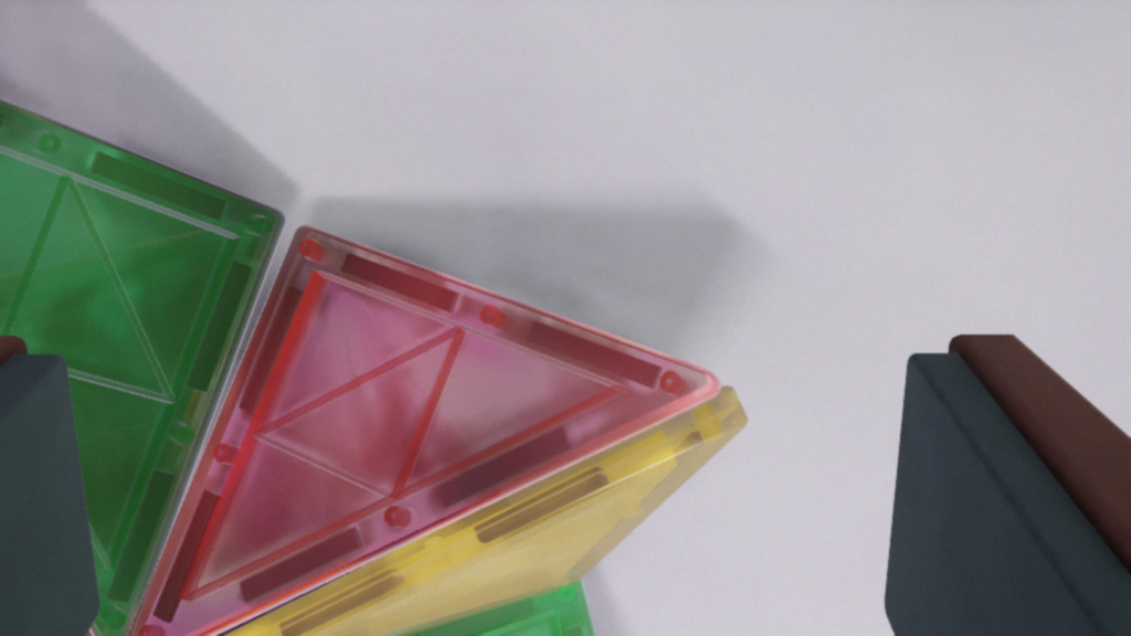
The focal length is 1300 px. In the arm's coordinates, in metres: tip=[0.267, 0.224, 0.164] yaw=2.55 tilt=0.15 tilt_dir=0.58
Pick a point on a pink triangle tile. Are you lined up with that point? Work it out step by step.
Pink triangle tile: pixel (351, 392)
Where the gripper would land: (576, 20)
Offset right in the picture ≈ -0.033 m
Offset up in the picture ≈ -0.048 m
Picture right, in the arm's axes = (cos(yaw), sin(yaw)) = (cos(2.55), sin(2.55)) = (-0.830, 0.558)
Picture up, in the arm's axes = (-sin(yaw), cos(yaw)) = (-0.558, -0.830)
Move = offset right * picture right + offset up * picture up = -0.033 * (-0.830, 0.558) + (-0.048) * (-0.558, -0.830) = (0.054, 0.021) m
Goal = tip + move = (0.267, 0.224) + (0.054, 0.021) = (0.321, 0.245) m
Length of the move = sqrt(0.054^2 + 0.021^2) = 0.058 m
Lined up (within 0.02 m)? 0.058 >= 0.02, so no
